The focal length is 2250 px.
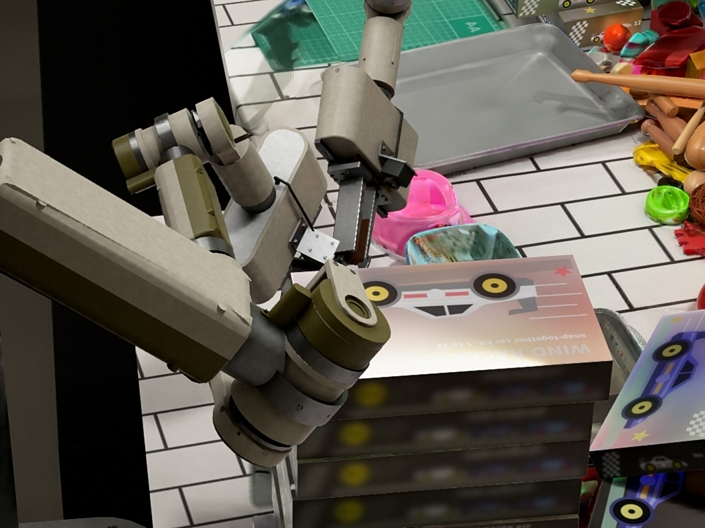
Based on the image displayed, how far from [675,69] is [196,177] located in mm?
1003

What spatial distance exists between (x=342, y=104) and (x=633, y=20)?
28.17 inches

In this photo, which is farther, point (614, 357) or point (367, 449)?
point (614, 357)

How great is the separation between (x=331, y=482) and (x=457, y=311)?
6.94 inches

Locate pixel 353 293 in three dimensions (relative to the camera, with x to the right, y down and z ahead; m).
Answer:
(0.001, 0.022, 1.652)

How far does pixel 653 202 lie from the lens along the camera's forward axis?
2.503m

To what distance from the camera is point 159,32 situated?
350.2cm

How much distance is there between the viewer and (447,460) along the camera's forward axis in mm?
1860

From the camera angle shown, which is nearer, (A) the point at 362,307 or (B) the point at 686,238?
(A) the point at 362,307

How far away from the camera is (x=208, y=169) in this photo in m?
3.183

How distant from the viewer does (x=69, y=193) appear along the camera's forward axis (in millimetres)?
1575

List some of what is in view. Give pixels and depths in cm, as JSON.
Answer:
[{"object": "dark car kit box", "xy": [462, 460], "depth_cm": 186.2}, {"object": "green round toy", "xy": [671, 198], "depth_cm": 251.9}]

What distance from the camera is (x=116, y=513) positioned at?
274.4cm

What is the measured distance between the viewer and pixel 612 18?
2812mm

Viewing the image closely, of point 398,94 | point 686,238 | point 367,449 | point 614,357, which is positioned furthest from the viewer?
point 398,94

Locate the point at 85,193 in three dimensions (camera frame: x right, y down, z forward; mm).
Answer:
(-189, -50, 1590)

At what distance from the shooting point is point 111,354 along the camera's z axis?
2.829 meters

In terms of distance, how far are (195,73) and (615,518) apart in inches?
62.51
